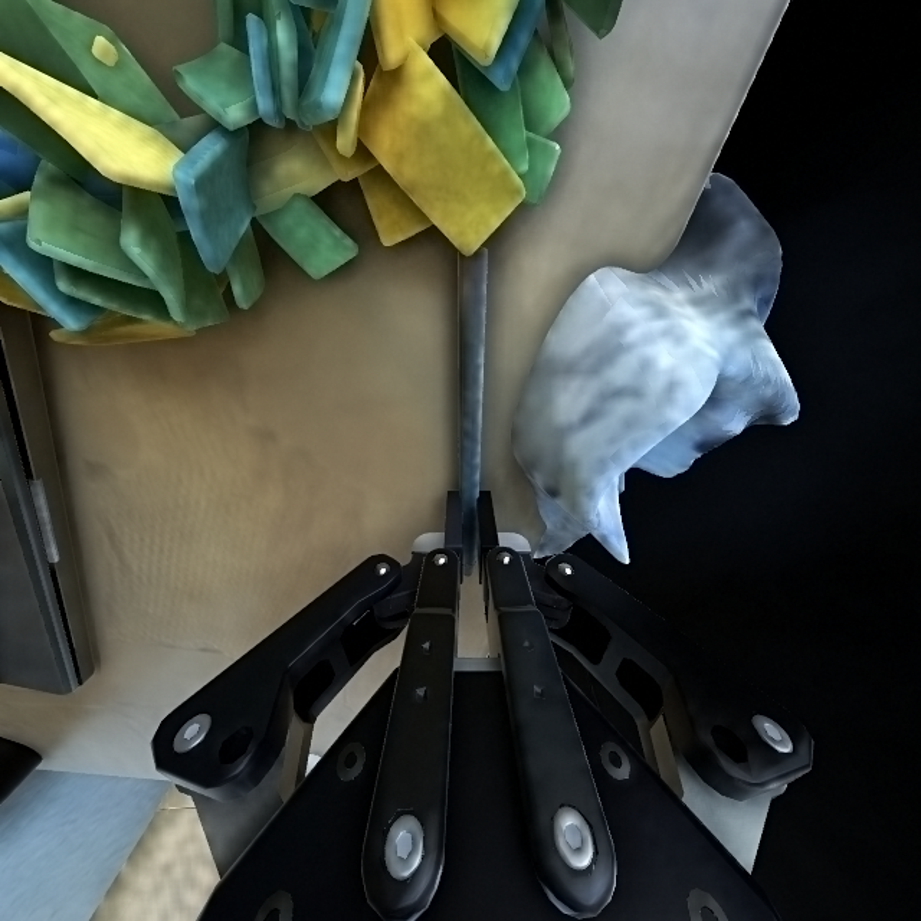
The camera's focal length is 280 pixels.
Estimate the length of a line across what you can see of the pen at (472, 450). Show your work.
Actual span ≈ 13.5 cm
Edges: (472, 253), (472, 572)
Apparent span = 572 - 253 = 319 px
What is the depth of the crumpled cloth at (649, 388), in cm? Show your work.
Actual span ≈ 6.6 cm
Edges: (571, 295), (705, 453)
Apparent span = √((705 - 571)² + (453 - 295)²) = 207 px
Distance = focal length · actual span / apparent span = 280 · 6.6 / 207 = 8.9 cm
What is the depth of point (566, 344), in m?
0.094
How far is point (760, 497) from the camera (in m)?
0.095
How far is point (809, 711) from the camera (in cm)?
8.2
